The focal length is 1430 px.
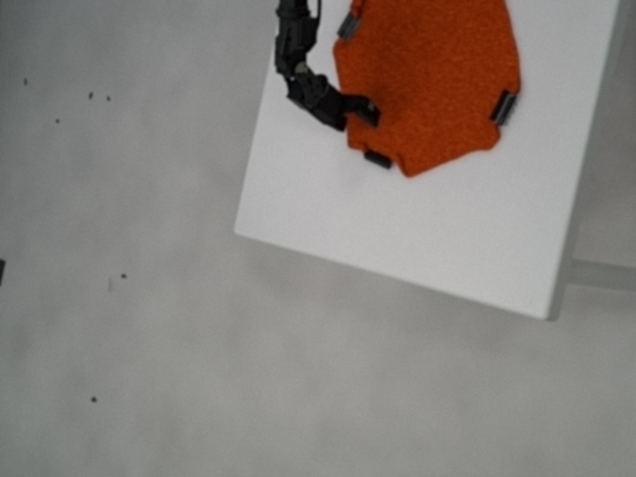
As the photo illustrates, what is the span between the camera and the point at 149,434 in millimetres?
3368

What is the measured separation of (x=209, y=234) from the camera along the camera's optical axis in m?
3.30

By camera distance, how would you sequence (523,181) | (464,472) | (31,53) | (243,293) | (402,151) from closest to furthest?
1. (523,181)
2. (402,151)
3. (464,472)
4. (243,293)
5. (31,53)

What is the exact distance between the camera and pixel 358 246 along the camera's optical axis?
6.877 ft

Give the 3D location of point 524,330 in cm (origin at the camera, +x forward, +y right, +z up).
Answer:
(275.2, 39.8, -17.6)

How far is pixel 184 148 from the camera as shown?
11.076 ft

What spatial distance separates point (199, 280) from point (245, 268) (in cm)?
14.5

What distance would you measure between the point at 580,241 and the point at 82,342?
4.582 ft

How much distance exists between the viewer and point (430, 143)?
2.03 metres

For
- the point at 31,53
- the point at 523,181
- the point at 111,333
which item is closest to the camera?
the point at 523,181

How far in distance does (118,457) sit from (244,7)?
43.81 inches

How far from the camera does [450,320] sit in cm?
286.1

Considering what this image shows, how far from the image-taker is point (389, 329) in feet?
9.69

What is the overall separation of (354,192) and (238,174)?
3.865 feet

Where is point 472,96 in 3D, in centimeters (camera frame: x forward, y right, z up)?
(198.8, 21.5, 19.8)

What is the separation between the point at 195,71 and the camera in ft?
11.07

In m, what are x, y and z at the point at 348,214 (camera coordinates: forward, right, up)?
(2.113, 0.045, 0.035)

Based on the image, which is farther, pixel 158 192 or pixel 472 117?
pixel 158 192

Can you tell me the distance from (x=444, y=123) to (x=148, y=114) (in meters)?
1.57

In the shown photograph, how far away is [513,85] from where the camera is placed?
1.94 metres

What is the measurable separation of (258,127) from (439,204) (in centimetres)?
37.1
